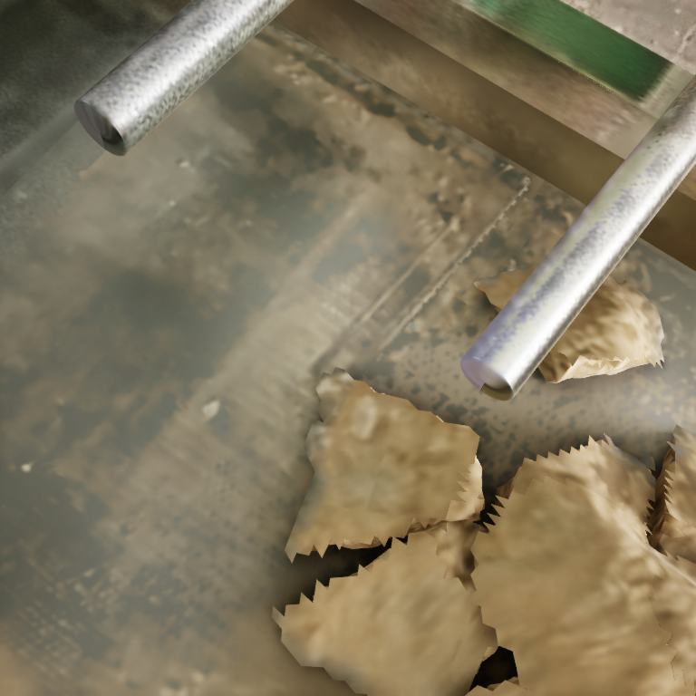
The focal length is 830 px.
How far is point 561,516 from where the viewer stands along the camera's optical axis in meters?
0.28

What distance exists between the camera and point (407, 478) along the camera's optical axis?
307 millimetres

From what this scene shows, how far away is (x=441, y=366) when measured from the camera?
13.54 inches

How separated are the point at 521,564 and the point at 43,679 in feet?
0.56

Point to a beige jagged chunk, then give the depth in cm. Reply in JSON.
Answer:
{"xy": [541, 576], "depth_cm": 27.3}

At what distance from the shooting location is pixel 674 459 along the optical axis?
0.33 metres

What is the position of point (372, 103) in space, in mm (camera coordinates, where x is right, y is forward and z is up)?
(11, 390, 115)

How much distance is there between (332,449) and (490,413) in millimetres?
67

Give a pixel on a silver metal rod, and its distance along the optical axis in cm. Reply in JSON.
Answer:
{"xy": [579, 256], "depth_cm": 26.3}

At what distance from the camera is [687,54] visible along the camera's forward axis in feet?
5.27

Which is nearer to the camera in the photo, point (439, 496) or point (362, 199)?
point (439, 496)

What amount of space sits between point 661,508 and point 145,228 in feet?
0.79

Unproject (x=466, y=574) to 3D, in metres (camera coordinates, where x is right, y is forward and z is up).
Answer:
(0.041, 0.287, -0.079)

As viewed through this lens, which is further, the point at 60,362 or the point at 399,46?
the point at 399,46

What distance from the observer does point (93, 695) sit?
29.1cm

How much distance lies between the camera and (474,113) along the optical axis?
1.223ft

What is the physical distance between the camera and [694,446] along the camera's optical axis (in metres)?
0.33

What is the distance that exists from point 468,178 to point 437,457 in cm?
13.9

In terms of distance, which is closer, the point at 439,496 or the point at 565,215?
the point at 439,496
